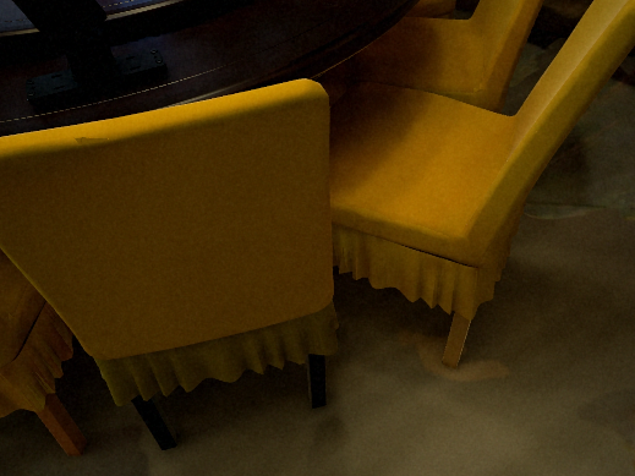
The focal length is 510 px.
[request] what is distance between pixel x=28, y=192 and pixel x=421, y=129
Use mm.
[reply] 830
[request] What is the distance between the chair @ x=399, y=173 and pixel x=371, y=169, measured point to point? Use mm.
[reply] 57
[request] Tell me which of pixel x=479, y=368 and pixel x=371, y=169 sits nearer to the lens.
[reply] pixel x=371, y=169
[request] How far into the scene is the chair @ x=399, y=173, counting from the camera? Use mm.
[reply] 1024
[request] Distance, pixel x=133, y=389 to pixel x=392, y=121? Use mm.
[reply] 761
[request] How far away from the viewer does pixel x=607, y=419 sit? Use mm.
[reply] 1143
